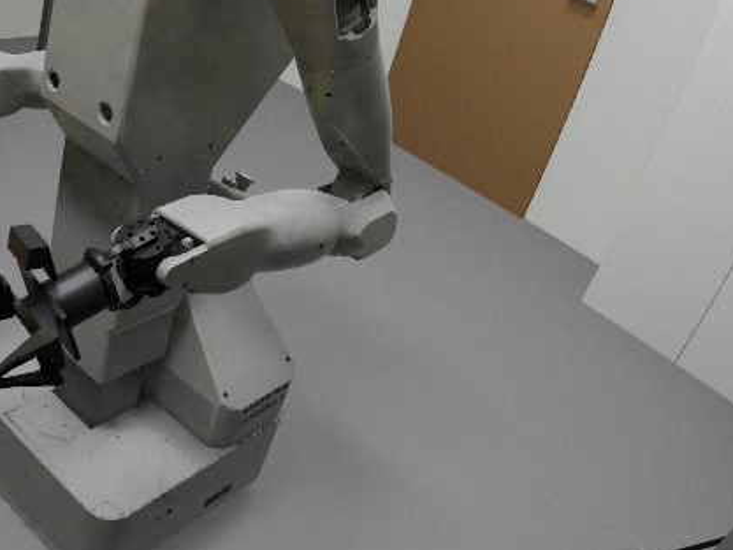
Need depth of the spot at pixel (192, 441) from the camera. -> Looks like 54.0 inches.
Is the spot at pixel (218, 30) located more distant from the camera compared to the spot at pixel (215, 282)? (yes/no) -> yes
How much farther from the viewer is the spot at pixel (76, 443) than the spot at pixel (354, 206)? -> It's 7.5 inches farther away.
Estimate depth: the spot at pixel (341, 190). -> About 44.0 inches from the camera.
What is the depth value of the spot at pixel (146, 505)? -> About 47.9 inches from the camera.
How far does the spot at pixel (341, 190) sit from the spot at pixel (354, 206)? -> That's roughly 2.2 inches.
